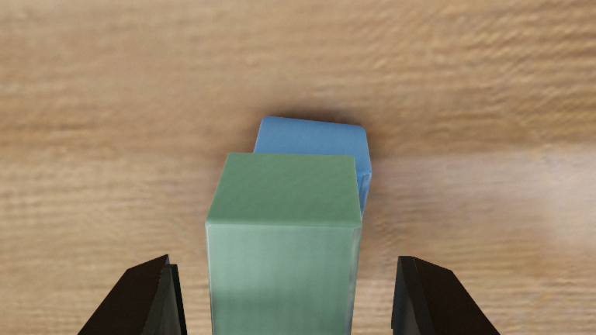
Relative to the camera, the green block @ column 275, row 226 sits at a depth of 101 mm.
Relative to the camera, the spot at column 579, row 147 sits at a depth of 158 mm.
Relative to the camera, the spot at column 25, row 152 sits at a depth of 160 mm.
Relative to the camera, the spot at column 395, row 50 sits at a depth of 145 mm.
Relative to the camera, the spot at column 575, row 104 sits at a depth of 152 mm.
